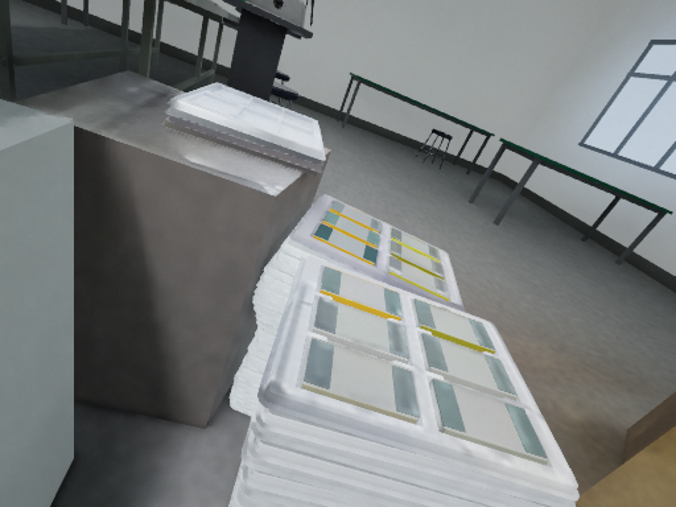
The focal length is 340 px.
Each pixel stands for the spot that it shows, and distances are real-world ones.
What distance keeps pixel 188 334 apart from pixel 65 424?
0.668 feet

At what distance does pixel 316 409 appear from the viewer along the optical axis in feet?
0.984

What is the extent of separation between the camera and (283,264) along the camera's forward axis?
22.85 inches

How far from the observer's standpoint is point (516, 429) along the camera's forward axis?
363mm

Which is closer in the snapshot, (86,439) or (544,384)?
(86,439)

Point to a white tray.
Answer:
(297,403)

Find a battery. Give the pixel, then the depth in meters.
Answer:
(510, 429), 0.360 meters

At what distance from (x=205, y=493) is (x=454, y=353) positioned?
52.9cm

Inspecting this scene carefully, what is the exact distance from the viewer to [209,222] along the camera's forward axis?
482 millimetres

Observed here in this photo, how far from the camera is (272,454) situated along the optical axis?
0.994 ft

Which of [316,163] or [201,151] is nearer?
[201,151]

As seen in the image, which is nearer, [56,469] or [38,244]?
[38,244]

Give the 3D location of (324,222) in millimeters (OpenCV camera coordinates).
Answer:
(-27, -60, 654)

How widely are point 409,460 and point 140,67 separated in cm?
209.9

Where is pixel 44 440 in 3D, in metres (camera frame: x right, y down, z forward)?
(-0.382, 0.243, 0.441)

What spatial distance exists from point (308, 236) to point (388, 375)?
28.8 cm

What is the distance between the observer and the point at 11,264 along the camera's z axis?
281mm

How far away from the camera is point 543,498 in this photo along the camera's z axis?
0.334 metres

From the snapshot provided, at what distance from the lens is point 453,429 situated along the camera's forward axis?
1.087 feet
